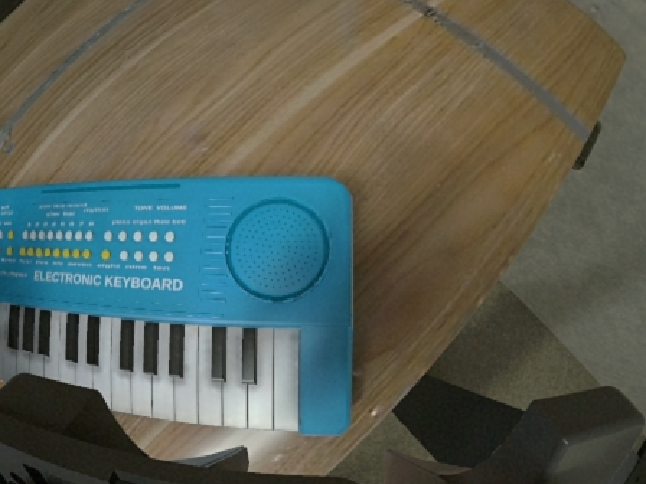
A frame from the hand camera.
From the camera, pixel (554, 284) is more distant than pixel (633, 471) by 67.9 cm.
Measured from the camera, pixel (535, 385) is 105.5 cm away.
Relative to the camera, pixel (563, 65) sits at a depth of 32.0 cm.
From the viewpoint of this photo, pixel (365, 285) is 26.3 cm away.
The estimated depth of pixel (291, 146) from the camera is 28.8 cm.
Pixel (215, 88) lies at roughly 30.2 cm from the camera.
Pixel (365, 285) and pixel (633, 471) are 33.8 cm apart.
